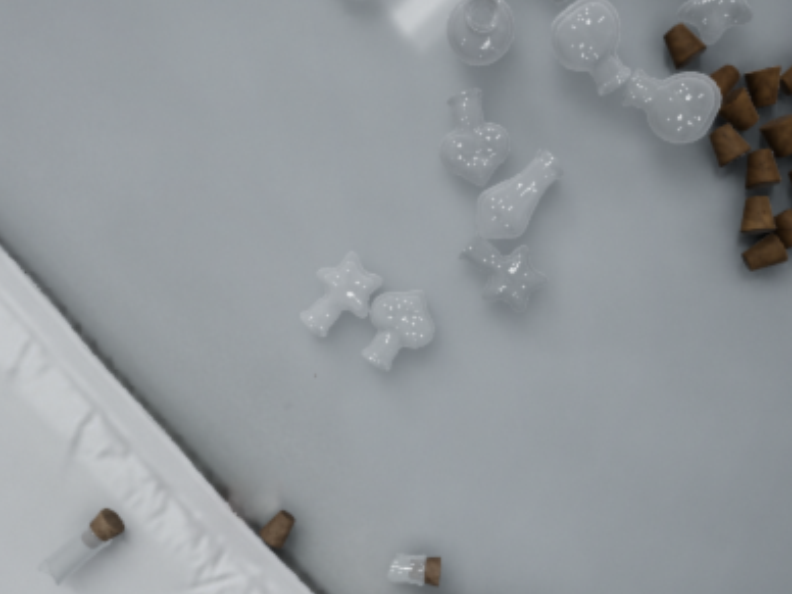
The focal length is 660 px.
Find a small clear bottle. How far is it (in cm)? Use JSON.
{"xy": [674, 121], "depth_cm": 17.4}
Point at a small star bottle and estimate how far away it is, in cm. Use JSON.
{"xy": [725, 1], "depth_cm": 17.4}
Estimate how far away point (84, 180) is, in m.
0.204
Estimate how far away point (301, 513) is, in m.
0.216
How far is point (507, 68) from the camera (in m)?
0.190
